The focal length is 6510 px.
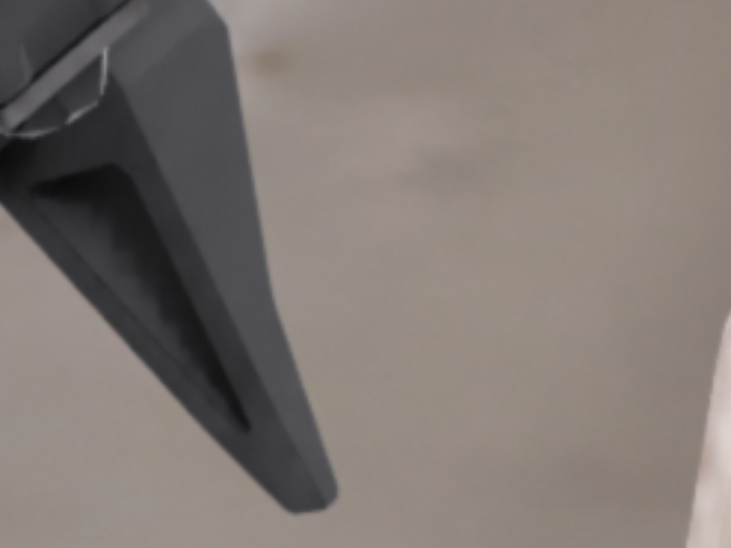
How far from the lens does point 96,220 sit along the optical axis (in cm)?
93.6

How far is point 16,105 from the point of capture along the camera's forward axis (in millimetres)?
810

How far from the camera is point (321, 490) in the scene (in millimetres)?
920

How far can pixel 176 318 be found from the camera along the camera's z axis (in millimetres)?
932

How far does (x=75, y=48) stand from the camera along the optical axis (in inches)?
32.03

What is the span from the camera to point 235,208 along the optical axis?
0.901 meters
